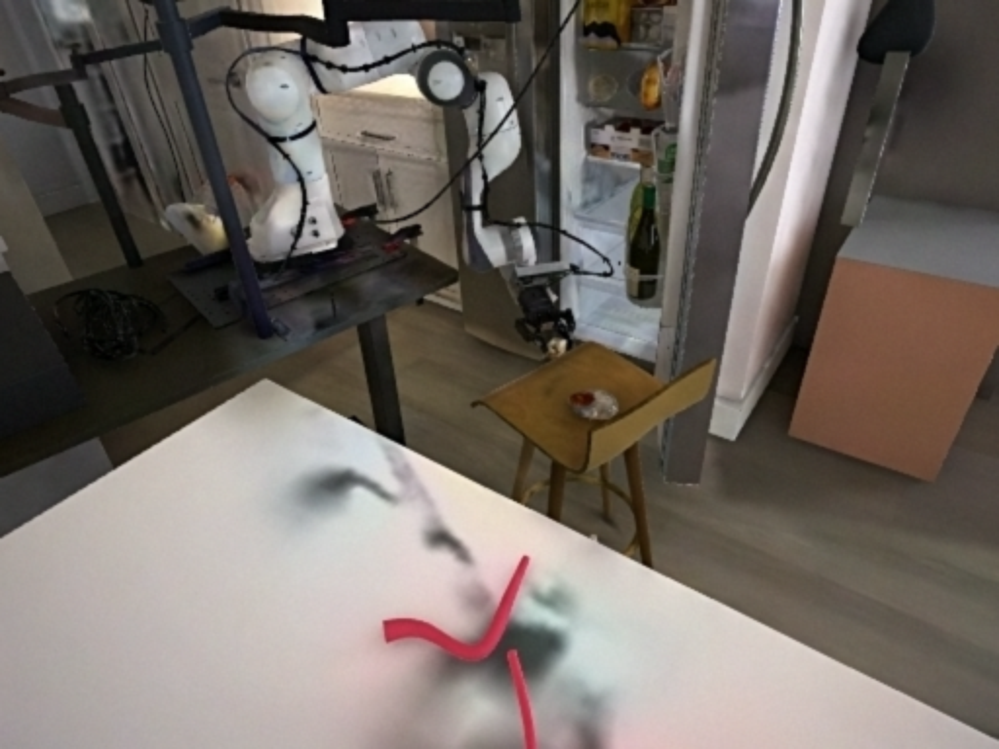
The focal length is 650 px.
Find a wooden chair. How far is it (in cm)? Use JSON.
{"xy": [545, 404], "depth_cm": 140.3}
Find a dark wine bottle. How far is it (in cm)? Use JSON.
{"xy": [642, 236], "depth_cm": 157.1}
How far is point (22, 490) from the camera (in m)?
1.706
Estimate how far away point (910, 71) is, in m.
1.943
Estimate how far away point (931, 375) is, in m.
1.803
